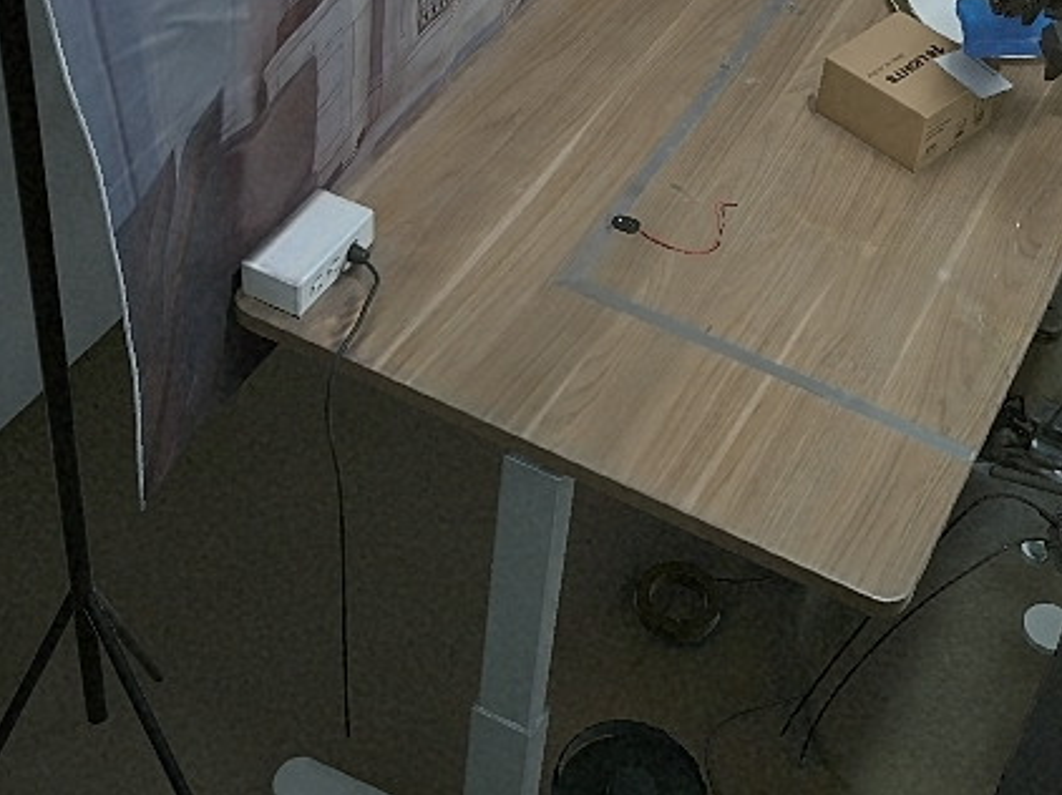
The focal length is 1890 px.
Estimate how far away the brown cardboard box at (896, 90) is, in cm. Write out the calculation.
Real size ≈ 17.4 cm
Edges: (859, 35), (939, 155)
Apparent size = √((939 − 859)² + (155 − 35)²) = 144 px
Depth = focal length × real size ÷ apparent size = 1890 × 17.4 ÷ 144 = 228.4 cm
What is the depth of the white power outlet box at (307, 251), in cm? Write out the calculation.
Real size ≈ 14.7 cm
Edges: (259, 300), (355, 204)
Apparent size = √((355 − 259)² + (300 − 204)²) = 136 px
Depth = focal length × real size ÷ apparent size = 1890 × 14.7 ÷ 136 = 204.3 cm
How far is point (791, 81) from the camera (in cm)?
232.9
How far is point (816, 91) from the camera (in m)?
2.319
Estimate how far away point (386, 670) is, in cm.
263.8
